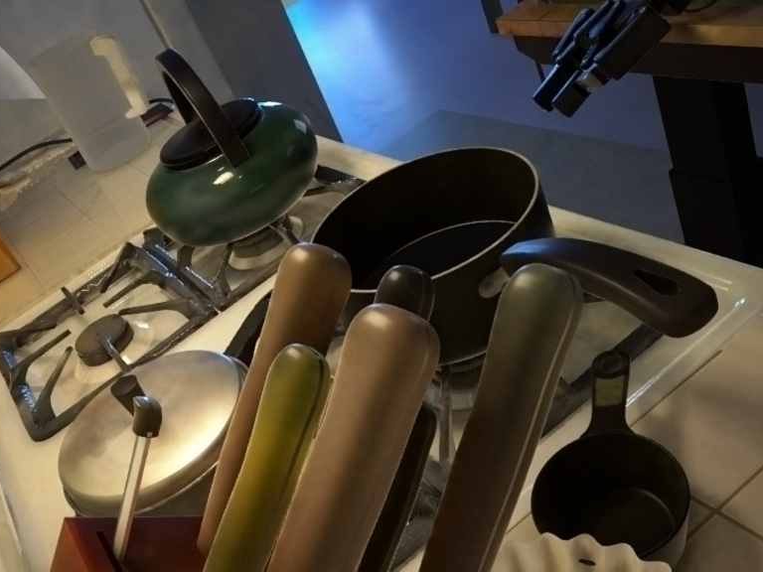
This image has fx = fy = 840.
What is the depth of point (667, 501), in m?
0.47
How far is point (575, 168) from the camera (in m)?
2.57
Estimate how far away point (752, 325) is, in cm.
55.5
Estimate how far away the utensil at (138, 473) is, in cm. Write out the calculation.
Physical size ≈ 5.1 cm
Edges: (129, 537), (149, 397)
Apparent size = √((149 - 129)² + (537 - 397)²) = 141 px
Distance from the camera = focal length · physical size / apparent size = 840 · 5.1 / 141 = 30.4 cm
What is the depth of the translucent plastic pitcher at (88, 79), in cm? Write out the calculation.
Physical size ≈ 23.1 cm
Edges: (63, 40), (136, 153)
Apparent size = √((136 - 63)² + (153 - 40)²) = 135 px
Distance from the camera = focal length · physical size / apparent size = 840 · 23.1 / 135 = 143.7 cm
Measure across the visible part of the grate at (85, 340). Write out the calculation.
Physical size ≈ 22.8 cm
Edges: (9, 395), (175, 276)
Apparent size = √((175 - 9)² + (395 - 276)²) = 204 px
